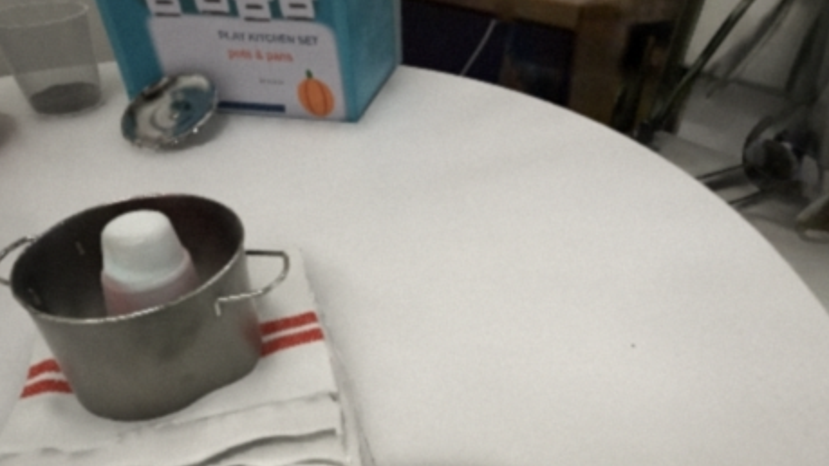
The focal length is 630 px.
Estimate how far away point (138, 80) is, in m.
0.596
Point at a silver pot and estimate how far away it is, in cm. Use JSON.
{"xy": [228, 349], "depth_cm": 27.5}
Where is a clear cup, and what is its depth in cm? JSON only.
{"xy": [62, 35], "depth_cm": 55.8}
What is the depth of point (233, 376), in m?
0.284
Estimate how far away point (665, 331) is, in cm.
34.3
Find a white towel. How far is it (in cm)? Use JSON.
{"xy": [291, 391], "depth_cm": 27.9}
